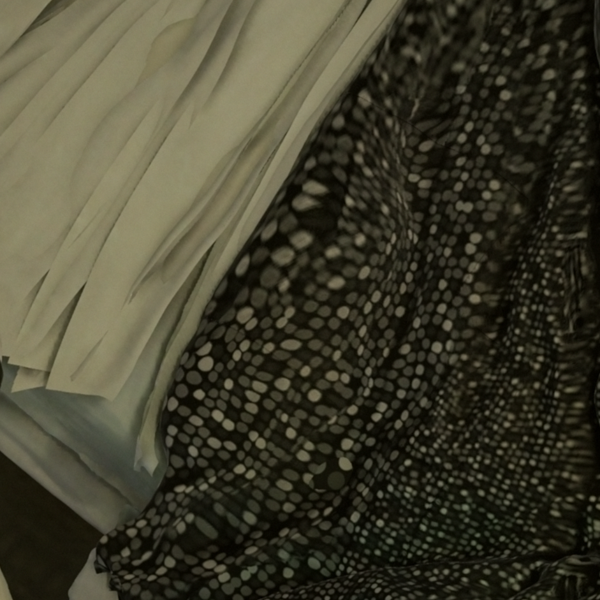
**Tell me the distance between the camera and the point at x=11, y=586.
A) 182 cm
B) 315 cm**
B) 315 cm

**Checking: how far is the point at x=456, y=512 from my camera right now?
A) 502 cm
B) 236 cm**
B) 236 cm

**What distance separates the point at x=497, y=134 from the camera?
A) 241 cm
B) 121 cm
C) 30 cm
D) 61 cm**
A) 241 cm

**Along the viewing direction, how far away is the point at x=133, y=597?
A) 244 cm
B) 459 cm
C) 69 cm
D) 130 cm**
A) 244 cm

**400 cm — is the point at x=126, y=95 closer than that to the camera?
A) No
B) Yes**
B) Yes

**If you measured straight from the point at x=474, y=557 to the point at x=11, y=586 with a ruler, what would you get?
A) 89 cm
B) 43 cm
C) 21 cm**
A) 89 cm

**Need depth of the point at x=386, y=585 from the camera.
A) 100 cm
B) 66 cm
C) 152 cm
D) 231 cm**
D) 231 cm

